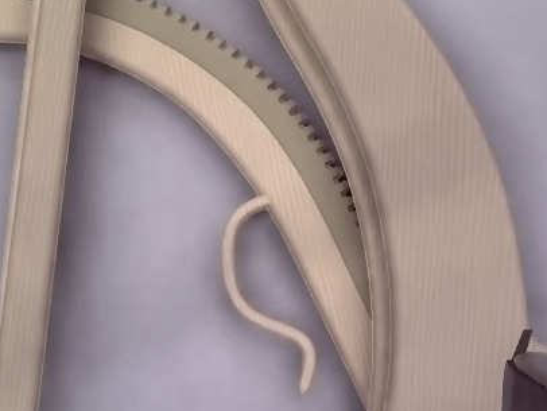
Input: What's the depth of the spot at pixel <422, 93> in this frame? In meters, please. Return JSON.
Output: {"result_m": 0.161}
Input: Estimate the camera's range to the spot at pixel <163, 375>. In meters, please. Return JSON.
Output: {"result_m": 0.170}
Input: What's the distance to the spot at pixel <10, 283> from the camera position? In meters, please. Return JSON.
Output: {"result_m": 0.155}
Input: How much is the distance from the spot at pixel <422, 93> to the spot at pixel <155, 330>? In meters, please. Return JSON.
Output: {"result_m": 0.053}
Input: Between the spot at pixel <513, 407> and the spot at pixel <155, 330>, how much farther out is the latter? In meters, please. Return JSON.
Output: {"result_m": 0.084}
Input: Please compute the straight-line distance between the spot at pixel <513, 407> and the spot at pixel <10, 283>. In meters, please. Return JSON.
Output: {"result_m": 0.087}
